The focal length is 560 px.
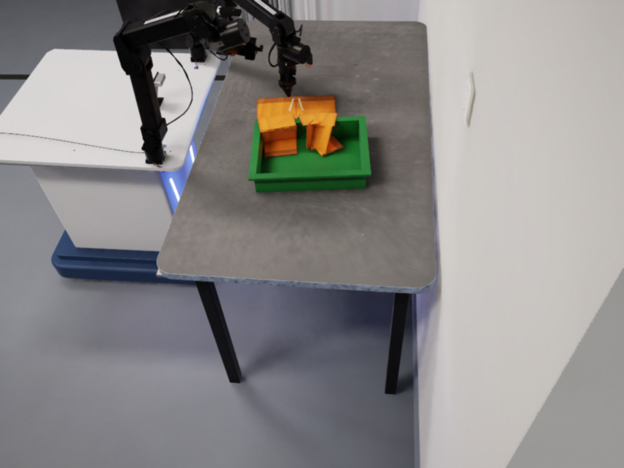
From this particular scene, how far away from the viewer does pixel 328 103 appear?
199.0cm

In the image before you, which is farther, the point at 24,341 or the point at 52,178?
the point at 24,341

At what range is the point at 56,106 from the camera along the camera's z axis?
204.3cm

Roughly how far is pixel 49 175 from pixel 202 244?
2.821 ft

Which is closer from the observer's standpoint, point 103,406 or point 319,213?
point 319,213

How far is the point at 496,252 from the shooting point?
0.841m

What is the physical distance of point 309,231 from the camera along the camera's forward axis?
1599 mm

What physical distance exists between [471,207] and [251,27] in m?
1.632

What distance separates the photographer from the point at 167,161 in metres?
1.827

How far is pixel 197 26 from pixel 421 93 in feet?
2.959

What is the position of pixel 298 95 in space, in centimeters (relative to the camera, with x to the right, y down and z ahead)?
(-4.7, -49.9, 203.8)

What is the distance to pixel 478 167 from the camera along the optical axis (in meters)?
1.018

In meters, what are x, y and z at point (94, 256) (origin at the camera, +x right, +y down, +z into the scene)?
(-0.918, 0.094, 2.375)

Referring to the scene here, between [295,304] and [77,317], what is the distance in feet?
2.996

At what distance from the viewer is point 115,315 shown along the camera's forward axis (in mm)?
2352

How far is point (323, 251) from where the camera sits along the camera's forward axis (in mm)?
1546
